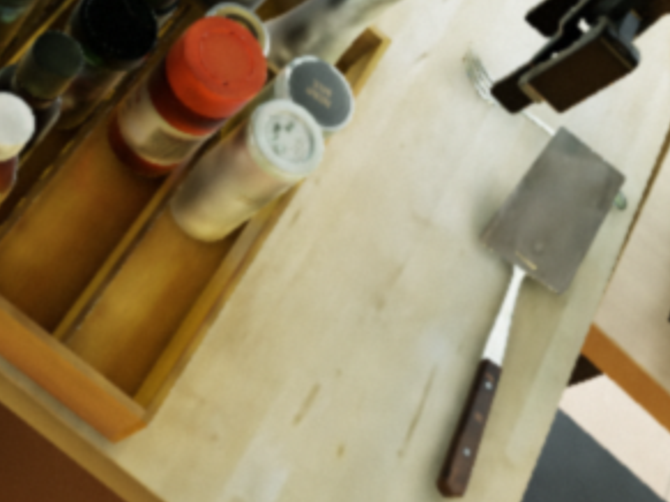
the surface at (634, 123) compared to the white shaker @ (242, 189), nearer: white shaker @ (242, 189)
the surface at (447, 399) observed depth (inches): 33.8
extra depth of the surface at (659, 413) over the surface at (164, 482) (inches): 11.3
the surface at (523, 8) camera depth (inches): 41.5
sensor-to-surface at (627, 164) distance (inches): 41.5
